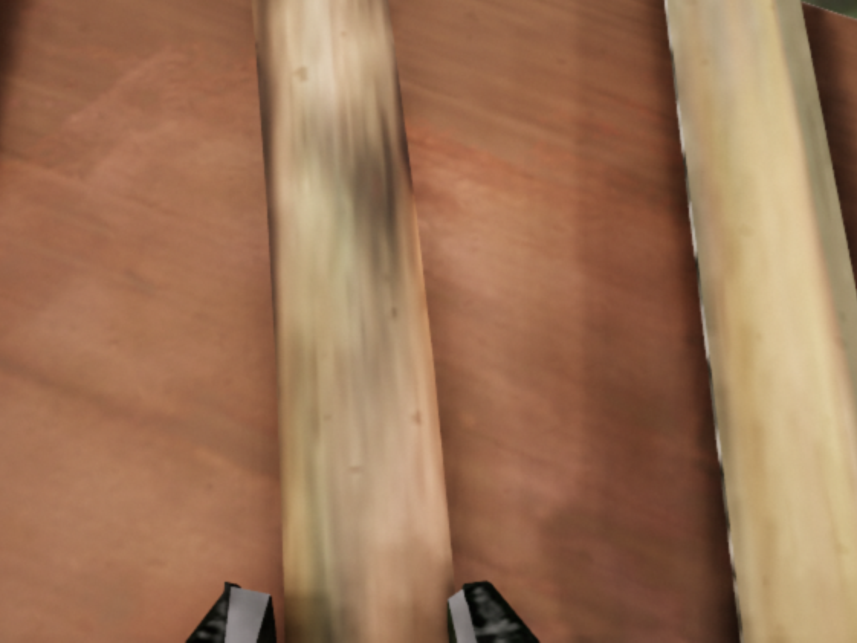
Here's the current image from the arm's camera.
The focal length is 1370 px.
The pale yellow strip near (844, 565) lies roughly 6.9 cm from the fingertips.
